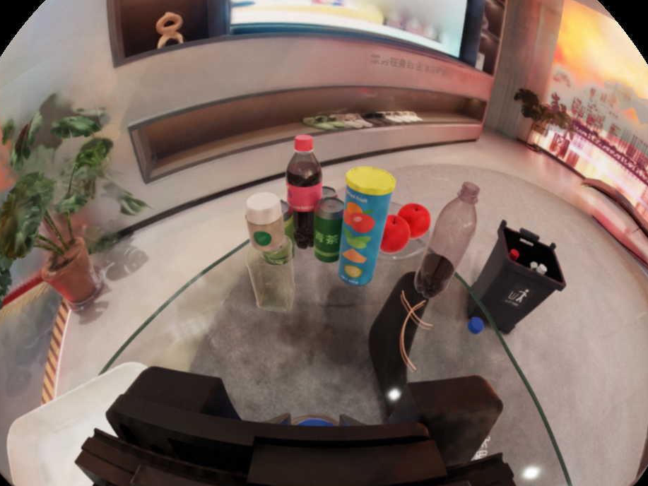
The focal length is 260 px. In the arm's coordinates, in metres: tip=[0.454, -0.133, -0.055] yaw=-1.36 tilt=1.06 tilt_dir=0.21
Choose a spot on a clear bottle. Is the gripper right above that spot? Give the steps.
Clear bottle: pixel (450, 244)
Going straight down, the gripper lands at: (313, 422)
Gap right in the image: about 0.192 m
Gap up in the image: about 0.240 m
Image right, in the arm's axes = (cos(yaw), sin(yaw)) = (cos(-1.36), sin(-1.36)) = (0.209, -0.978)
Image up, in the arm's axes = (-sin(yaw), cos(yaw)) = (0.978, 0.209)
Move = gap right * image right + gap up * image up = 0.192 * (0.209, -0.978) + 0.240 * (0.978, 0.209) = (0.275, -0.138) m
New position = tip + move = (0.454, -0.133) + (0.275, -0.138) = (0.729, -0.271) m
Distance to move = sqrt(0.275^2 + (-0.138)^2) = 0.308 m
Lined up (within 0.02 m)? 0.308 >= 0.02, so no
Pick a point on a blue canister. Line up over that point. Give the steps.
Blue canister: pixel (360, 263)
Going straight down, the gripper lands at: (313, 422)
Gap right in the image: about 0.067 m
Gap up in the image: about 0.271 m
Image right, in the arm's axes = (cos(yaw), sin(yaw)) = (cos(-1.36), sin(-1.36)) = (0.209, -0.978)
Image up, in the arm's axes = (-sin(yaw), cos(yaw)) = (0.978, 0.209)
Move = gap right * image right + gap up * image up = 0.067 * (0.209, -0.978) + 0.271 * (0.978, 0.209) = (0.279, -0.009) m
New position = tip + move = (0.454, -0.133) + (0.279, -0.009) = (0.733, -0.142) m
Distance to move = sqrt(0.279^2 + (-0.009)^2) = 0.279 m
Lined up to begin with (within 0.02 m)? 0.279 >= 0.02, so no
